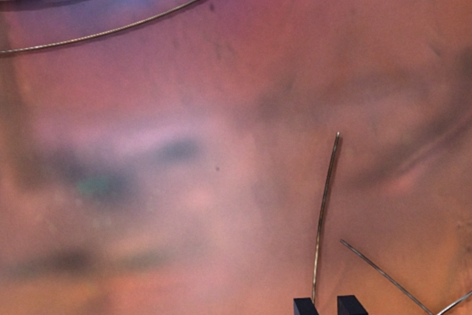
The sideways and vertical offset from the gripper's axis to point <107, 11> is 111 millimeters left and 150 millimeters up.
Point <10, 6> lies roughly 234 millimeters from the fingertips.
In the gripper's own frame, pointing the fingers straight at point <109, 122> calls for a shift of 112 millimeters left and 88 millimeters up.
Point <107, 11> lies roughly 197 millimeters from the fingertips.
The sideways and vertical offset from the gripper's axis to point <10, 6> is 166 millimeters left and 153 millimeters up.
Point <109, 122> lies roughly 155 millimeters from the fingertips.
